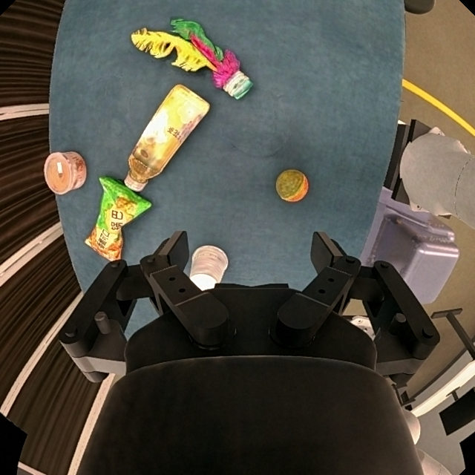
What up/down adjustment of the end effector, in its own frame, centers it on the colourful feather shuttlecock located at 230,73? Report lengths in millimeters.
up: 178 millimeters

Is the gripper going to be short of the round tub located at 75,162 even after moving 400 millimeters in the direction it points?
no

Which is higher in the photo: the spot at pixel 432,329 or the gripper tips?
the gripper tips

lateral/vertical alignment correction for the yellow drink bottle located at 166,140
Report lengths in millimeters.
left: 122 millimeters; up: 75 millimeters

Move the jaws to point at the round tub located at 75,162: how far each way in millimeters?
left: 339 millimeters; up: 60 millimeters

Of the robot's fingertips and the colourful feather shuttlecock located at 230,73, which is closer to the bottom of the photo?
the robot's fingertips

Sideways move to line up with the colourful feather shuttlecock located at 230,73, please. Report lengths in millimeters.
left: 28 millimeters

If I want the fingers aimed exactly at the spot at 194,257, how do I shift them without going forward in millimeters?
left: 106 millimeters; down: 151 millimeters

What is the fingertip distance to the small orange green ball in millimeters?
roughly 206 millimeters

